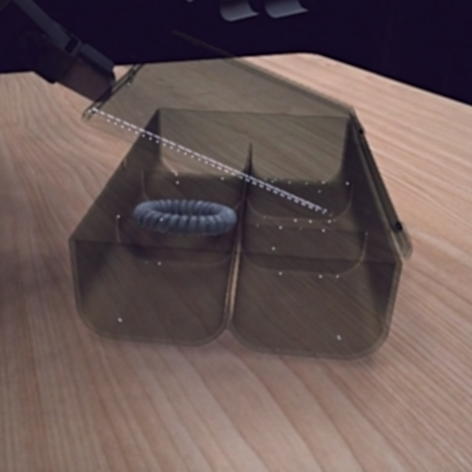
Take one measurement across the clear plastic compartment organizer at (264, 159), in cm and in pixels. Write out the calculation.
Actual size ≈ 12.9 cm
Edge pixels: (107, 182), (394, 208)
Apparent size = sqrt((394 - 107)^2 + (208 - 182)^2) = 288 px
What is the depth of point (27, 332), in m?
0.245
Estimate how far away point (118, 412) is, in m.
0.205
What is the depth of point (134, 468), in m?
0.184
